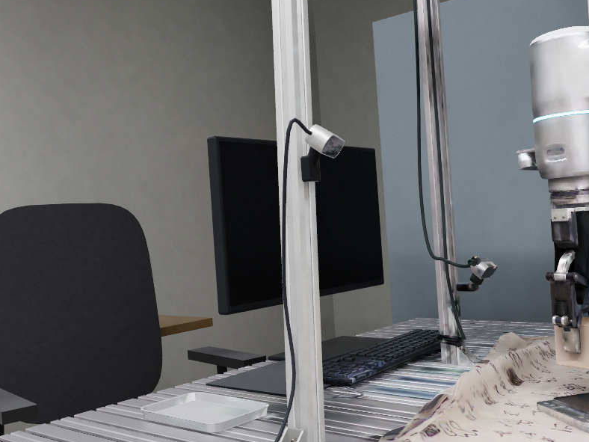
Is the point at (285,110) more remote from the camera than the shallow white container at (192,408)?
no
What's the distance to the black keyboard at (354,371) from the camera position?
1.14 m
Please determine how far apart the shallow white container at (192,408) and the black keyboard at (354,371) are.
0.27 m
which of the point at (401,228) and the point at (377,271) does the camera see from farther away
the point at (401,228)
How far is the point at (473,181) from me, looking through this camera?
1.79 m
What depth does the camera see the point at (49,328) at?
1.75 m
Judging from the image, how far is the point at (467,249) from the point at (401,228)?
0.20 m
For this image, determine the depth of the point at (467,249).
1.80 m
